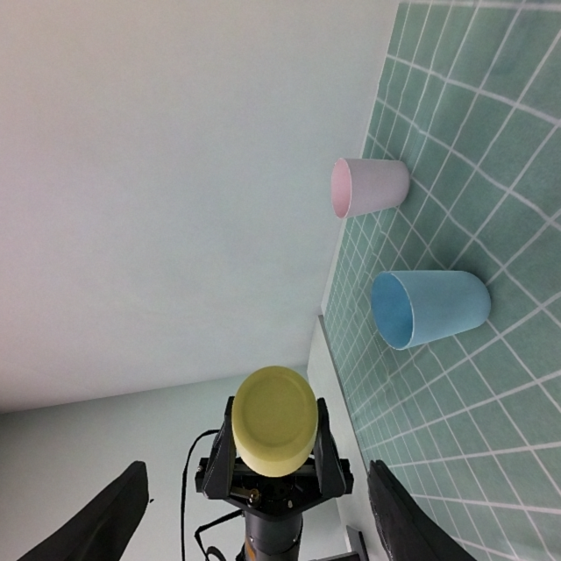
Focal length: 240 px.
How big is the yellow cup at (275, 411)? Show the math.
Actual size: about 8.4 cm
Opposite edges: (275, 365), (275, 476)
Size in the image = 476 - 365 = 111 px
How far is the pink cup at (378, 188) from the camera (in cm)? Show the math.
Actual size: about 10.3 cm
Opposite edges: (330, 188), (409, 188)
Size in the image = 409 - 330 = 79 px
Depth = focal length * actual size / size in the image = 240 * 10.3 / 79 = 31.3 cm
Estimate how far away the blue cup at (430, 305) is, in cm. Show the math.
Actual size: about 6.4 cm
Opposite edges: (430, 271), (430, 341)
Size in the image = 341 - 271 = 70 px
Depth = focal length * actual size / size in the image = 240 * 6.4 / 70 = 21.9 cm
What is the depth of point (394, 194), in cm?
30.0
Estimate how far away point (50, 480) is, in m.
1.119
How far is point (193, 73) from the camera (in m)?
0.307
